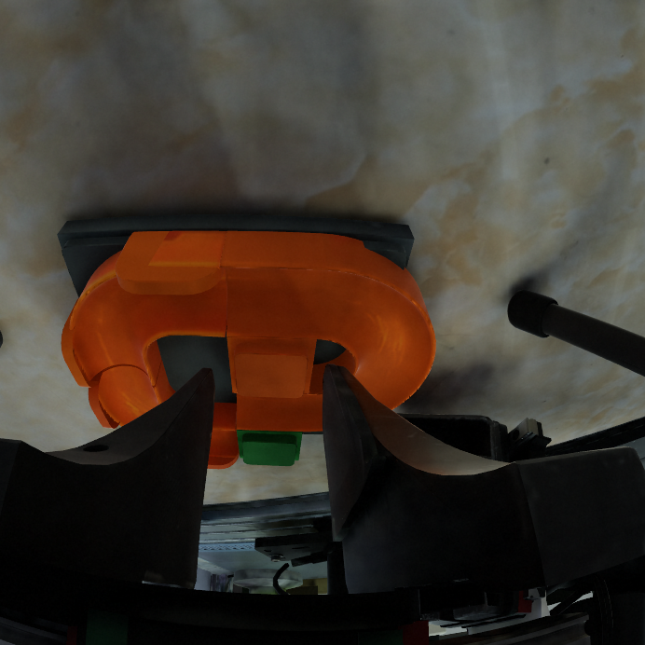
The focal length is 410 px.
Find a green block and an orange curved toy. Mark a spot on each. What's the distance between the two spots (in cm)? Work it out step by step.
Green block: at (280, 448), depth: about 19.4 cm
Orange curved toy: at (272, 300), depth: about 14.0 cm
Offset in the image plane: about 6.4 cm
Depth offset = 19.4 - 14.0 = 5.4 cm
Distance = sqrt(offset in the image plane^2 + depth offset^2) = sqrt(6.4^2 + 5.4^2) = 8.4 cm
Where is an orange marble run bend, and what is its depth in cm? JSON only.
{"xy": [166, 264], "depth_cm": 11.7}
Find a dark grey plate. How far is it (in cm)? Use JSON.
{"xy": [100, 240], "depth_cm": 13.0}
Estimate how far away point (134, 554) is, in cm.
6.6
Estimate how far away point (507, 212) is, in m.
0.129
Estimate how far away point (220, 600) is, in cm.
2.7
